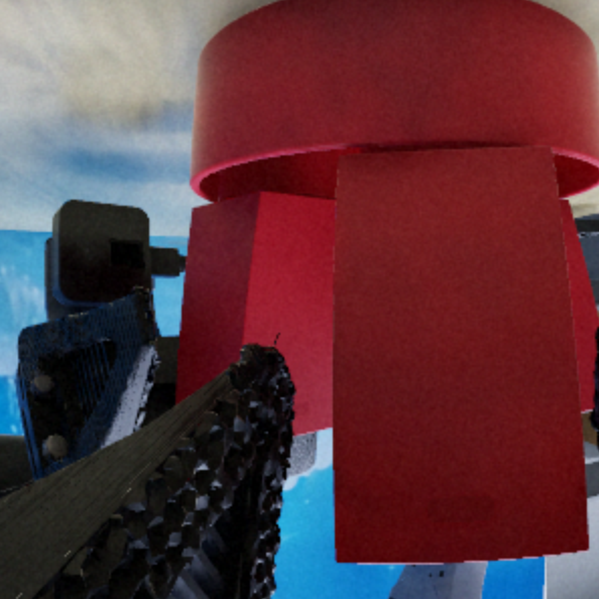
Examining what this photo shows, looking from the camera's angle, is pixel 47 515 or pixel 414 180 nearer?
pixel 47 515

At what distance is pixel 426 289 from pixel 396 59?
3.8cm

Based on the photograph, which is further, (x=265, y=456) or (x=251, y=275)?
(x=251, y=275)

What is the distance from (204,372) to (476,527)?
9.1 centimetres

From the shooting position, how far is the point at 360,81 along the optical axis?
0.283 feet

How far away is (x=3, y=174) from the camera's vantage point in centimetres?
26.3

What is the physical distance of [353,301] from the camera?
0.273 ft

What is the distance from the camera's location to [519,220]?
0.080m

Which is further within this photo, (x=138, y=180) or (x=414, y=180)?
(x=138, y=180)

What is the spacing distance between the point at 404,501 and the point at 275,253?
7.0 centimetres

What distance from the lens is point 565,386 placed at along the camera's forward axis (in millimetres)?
73

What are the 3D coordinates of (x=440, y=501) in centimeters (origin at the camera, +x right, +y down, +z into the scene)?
(1.8, 2.8, 7.4)

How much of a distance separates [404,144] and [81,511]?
0.069m

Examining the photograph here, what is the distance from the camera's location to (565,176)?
5.52 inches

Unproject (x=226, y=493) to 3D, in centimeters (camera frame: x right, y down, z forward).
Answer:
(-1.0, 2.6, 7.4)

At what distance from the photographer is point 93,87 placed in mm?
142

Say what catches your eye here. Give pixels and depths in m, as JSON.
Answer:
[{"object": "red leg", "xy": [478, 414], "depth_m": 0.075}]

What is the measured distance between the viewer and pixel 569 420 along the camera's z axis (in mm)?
72
